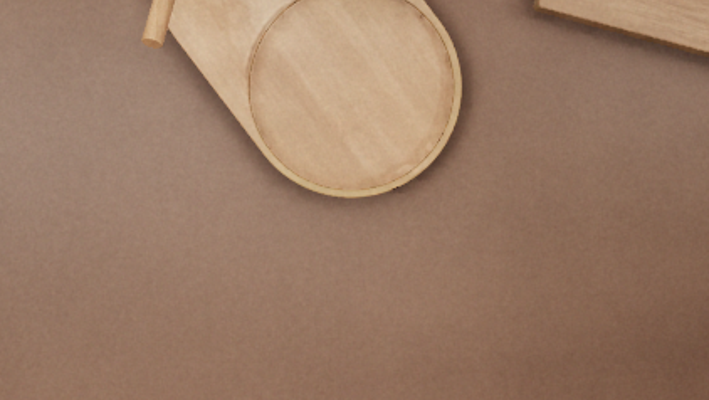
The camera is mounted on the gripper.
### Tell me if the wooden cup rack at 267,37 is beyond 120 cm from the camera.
no

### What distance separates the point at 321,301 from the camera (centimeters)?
approx. 59.1 cm

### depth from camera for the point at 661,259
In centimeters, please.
approx. 59.0 cm

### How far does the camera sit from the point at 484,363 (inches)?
approx. 23.4 in

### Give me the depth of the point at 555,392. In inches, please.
approx. 23.4 in

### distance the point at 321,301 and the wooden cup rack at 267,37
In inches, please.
approx. 6.4 in

